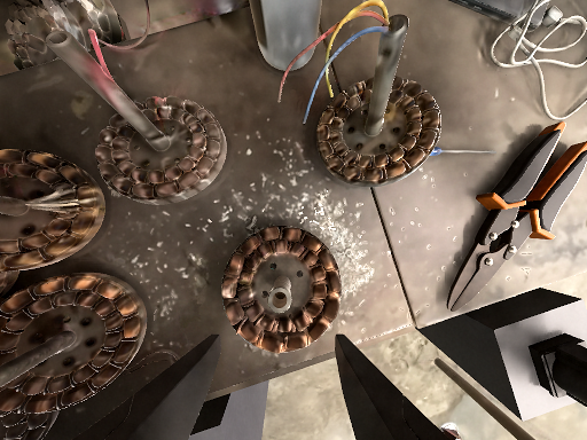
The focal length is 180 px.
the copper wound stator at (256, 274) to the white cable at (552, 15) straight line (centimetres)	53
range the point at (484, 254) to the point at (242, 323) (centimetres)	32
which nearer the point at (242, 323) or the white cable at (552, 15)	point at (242, 323)
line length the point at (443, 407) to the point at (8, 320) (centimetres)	199
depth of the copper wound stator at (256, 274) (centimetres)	21
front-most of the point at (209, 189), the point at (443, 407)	point at (209, 189)
